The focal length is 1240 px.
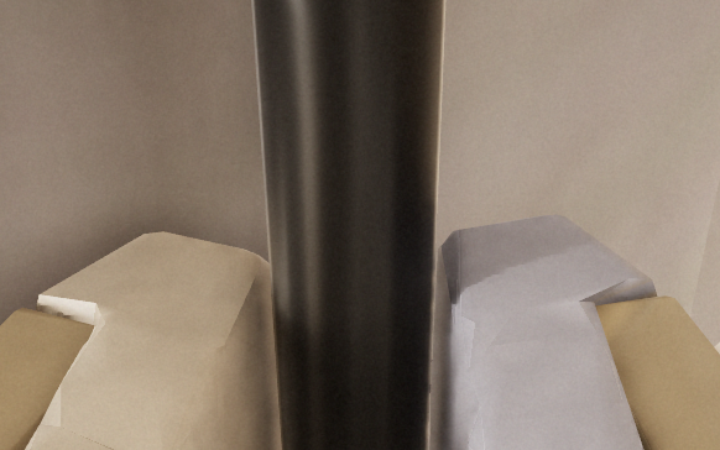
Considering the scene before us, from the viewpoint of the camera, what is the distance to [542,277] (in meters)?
0.067

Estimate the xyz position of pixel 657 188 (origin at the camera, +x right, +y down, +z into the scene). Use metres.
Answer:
(0.039, -0.005, 0.162)

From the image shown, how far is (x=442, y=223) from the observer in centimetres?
12.5

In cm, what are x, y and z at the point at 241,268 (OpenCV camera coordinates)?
(-0.7, 0.3, 7.1)

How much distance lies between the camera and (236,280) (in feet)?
0.228

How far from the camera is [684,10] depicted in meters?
0.145

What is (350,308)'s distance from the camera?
6.4cm

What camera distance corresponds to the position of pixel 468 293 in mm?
67

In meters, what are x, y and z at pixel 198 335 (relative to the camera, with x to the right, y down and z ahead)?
(-0.008, 0.006, 0.063)

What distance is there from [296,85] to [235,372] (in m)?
0.017

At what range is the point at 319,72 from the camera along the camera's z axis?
5.6 centimetres

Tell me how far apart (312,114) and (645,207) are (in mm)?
112

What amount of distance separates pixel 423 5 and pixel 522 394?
0.061 ft

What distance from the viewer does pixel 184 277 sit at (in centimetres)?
6.9

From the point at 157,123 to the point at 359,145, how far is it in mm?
34

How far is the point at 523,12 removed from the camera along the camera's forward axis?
0.119m

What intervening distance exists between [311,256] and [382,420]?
0.041 feet
